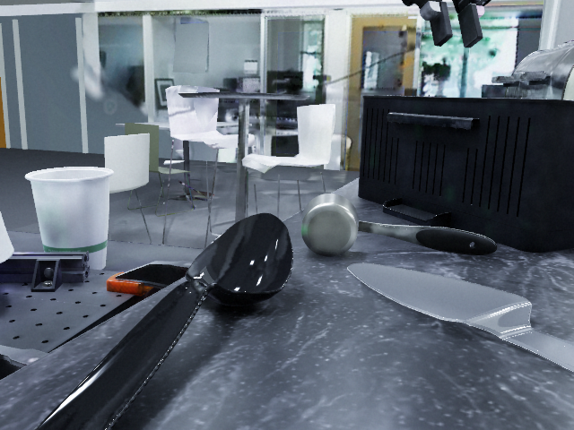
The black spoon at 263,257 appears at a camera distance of 34.1 cm.
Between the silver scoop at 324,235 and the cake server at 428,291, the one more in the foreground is the cake server.
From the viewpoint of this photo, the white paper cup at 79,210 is 60.1 cm away.
